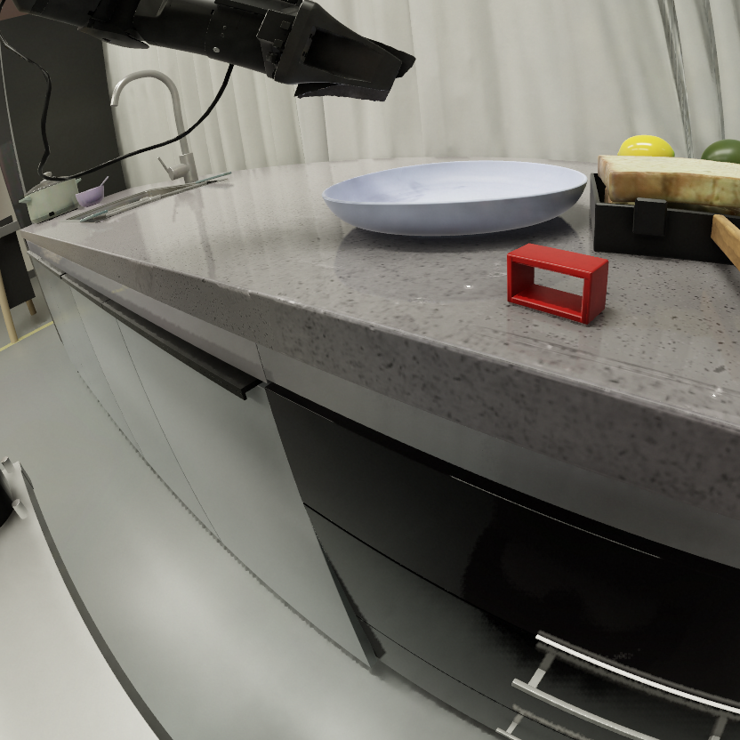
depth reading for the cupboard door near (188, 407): 55.5 centimetres
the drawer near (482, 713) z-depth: 49.7 centimetres
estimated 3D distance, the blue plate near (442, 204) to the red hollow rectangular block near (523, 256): 9.1 centimetres
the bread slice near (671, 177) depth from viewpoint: 20.5 centimetres
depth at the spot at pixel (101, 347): 90.2 centimetres
